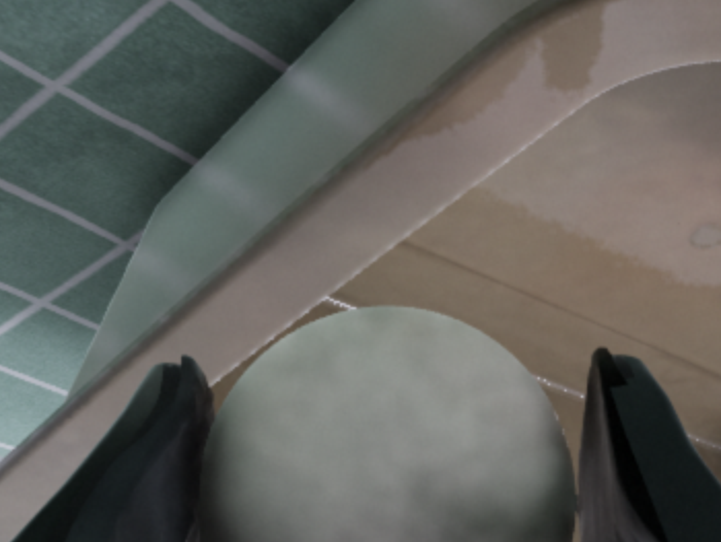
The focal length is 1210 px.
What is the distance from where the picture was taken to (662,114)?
270mm

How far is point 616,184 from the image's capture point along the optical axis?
11.48 inches

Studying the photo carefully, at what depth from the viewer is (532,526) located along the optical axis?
117 millimetres

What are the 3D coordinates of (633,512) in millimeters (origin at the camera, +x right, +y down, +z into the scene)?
(25, 22, 109)

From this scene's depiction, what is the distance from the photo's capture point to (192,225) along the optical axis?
25.7cm

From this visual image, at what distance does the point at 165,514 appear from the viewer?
0.117 m

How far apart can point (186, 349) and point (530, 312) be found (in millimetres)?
175

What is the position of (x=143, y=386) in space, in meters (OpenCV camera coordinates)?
(-0.023, 0.012, 0.130)

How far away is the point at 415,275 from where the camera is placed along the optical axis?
0.327 meters

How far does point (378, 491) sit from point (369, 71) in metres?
0.111

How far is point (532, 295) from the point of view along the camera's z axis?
33.3 centimetres

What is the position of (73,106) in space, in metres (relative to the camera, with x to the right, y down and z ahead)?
(-0.065, -0.037, 0.275)

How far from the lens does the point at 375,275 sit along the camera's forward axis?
0.327 metres

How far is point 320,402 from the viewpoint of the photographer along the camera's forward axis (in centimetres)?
11.6
